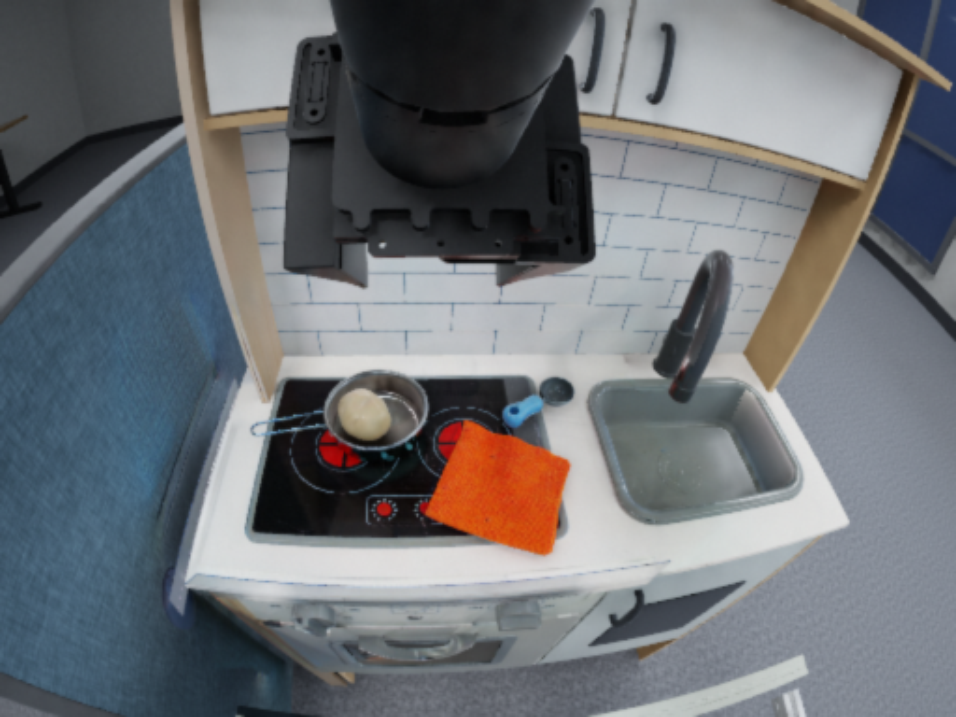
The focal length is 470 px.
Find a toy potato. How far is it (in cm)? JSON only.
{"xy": [355, 419], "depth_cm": 40.9}
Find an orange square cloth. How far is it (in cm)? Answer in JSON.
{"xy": [523, 510], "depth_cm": 38.7}
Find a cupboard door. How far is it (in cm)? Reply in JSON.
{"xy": [704, 73], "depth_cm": 28.0}
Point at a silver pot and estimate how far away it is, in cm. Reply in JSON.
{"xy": [409, 411], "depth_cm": 46.2}
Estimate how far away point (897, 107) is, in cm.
27.8
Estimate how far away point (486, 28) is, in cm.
6.4
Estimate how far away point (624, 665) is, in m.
0.817
